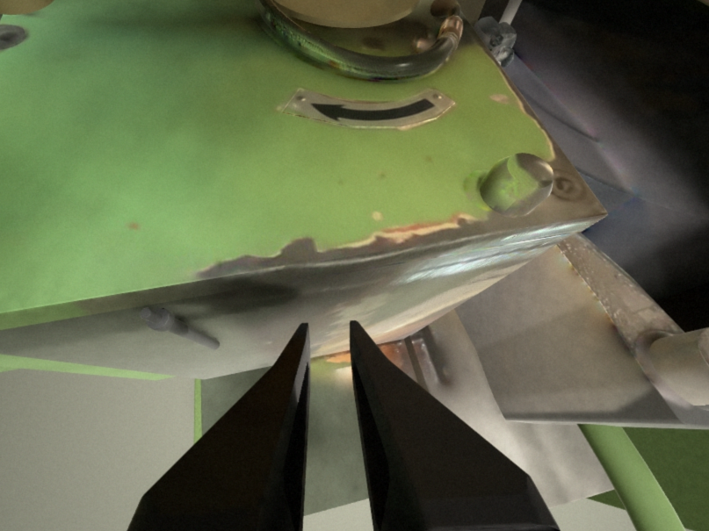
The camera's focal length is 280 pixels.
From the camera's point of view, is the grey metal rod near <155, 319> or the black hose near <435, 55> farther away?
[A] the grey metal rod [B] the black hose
B
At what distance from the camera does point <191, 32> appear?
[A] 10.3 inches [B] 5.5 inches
B
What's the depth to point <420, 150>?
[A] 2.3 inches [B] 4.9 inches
B
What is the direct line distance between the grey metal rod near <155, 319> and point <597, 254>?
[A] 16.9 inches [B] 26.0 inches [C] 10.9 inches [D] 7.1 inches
C
